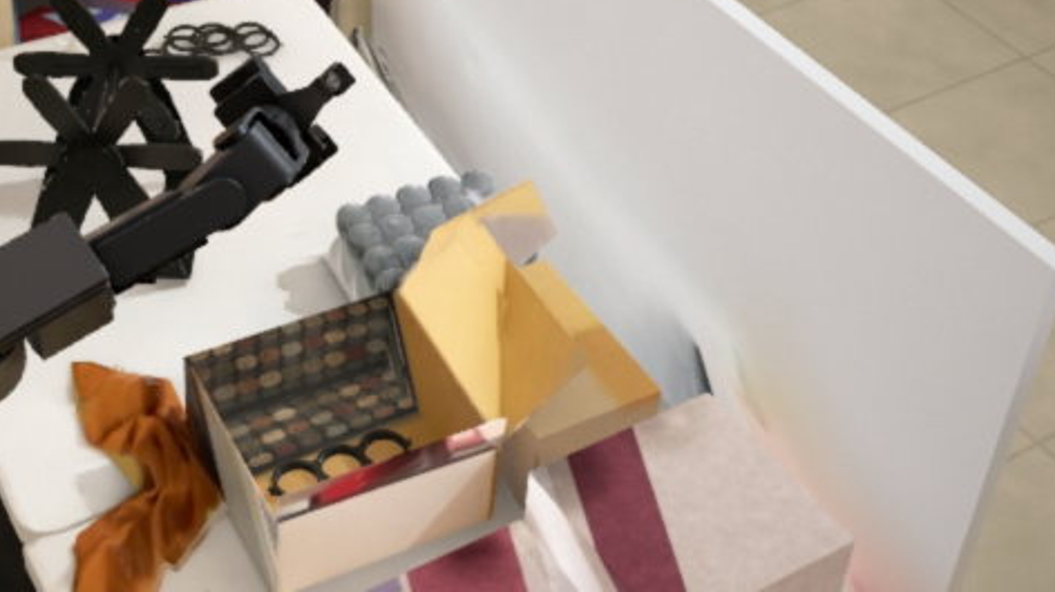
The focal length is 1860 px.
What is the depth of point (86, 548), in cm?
194.0
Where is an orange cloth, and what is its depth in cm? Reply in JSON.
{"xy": [168, 445], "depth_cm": 201.5}
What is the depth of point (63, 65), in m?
2.297
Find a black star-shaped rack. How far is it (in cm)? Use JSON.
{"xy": [70, 184], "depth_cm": 216.9}
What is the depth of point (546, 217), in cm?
217.4
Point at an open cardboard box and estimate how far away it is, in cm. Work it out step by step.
Position in the image: (410, 349)
Edges: (223, 496), (559, 324)
Size in the image = sqrt((559 - 223)^2 + (496 - 324)^2) = 377 px
True size ≈ 39.6 cm
Depth = focal length * true size / size in the image = 1860 * 39.6 / 377 = 195.4 cm
